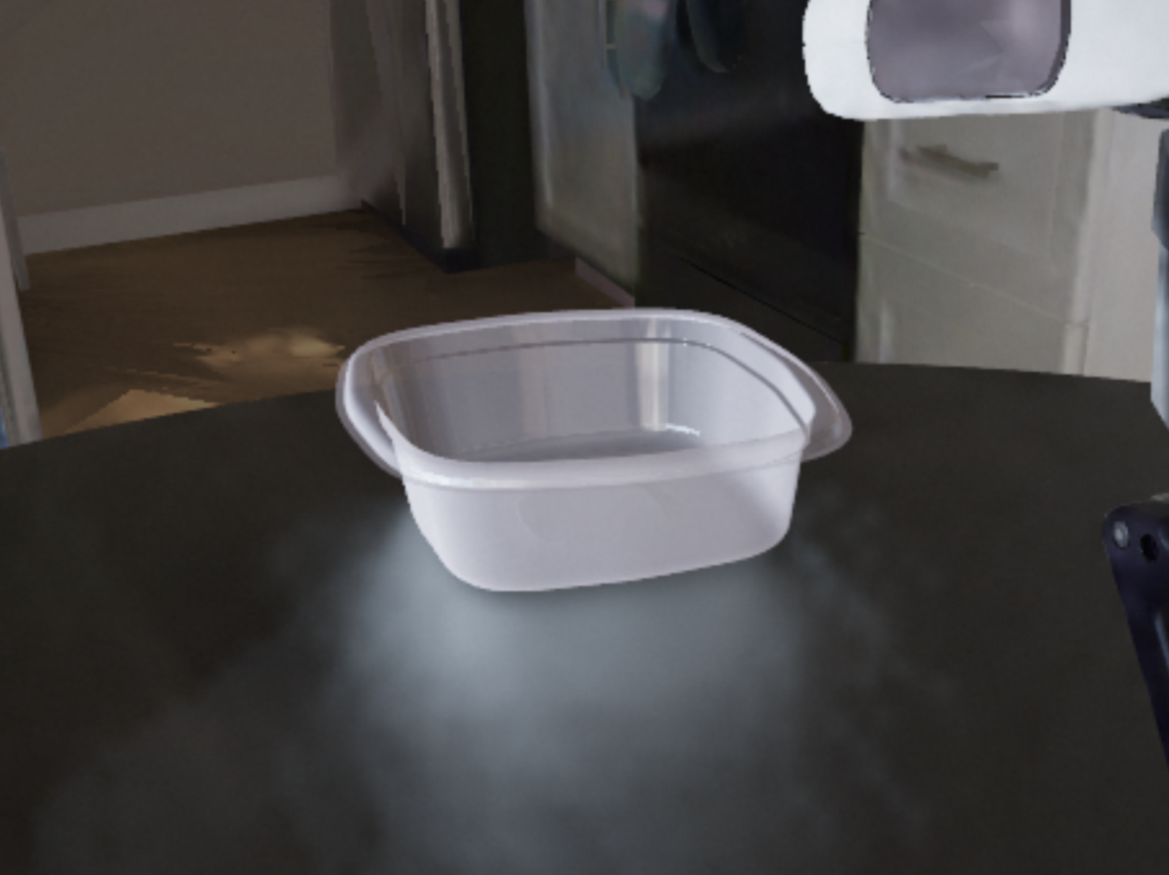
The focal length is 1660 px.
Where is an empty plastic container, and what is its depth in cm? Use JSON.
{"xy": [525, 496], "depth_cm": 55.5}
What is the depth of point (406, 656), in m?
0.550
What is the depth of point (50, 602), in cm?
60.5
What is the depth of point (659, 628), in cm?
55.5
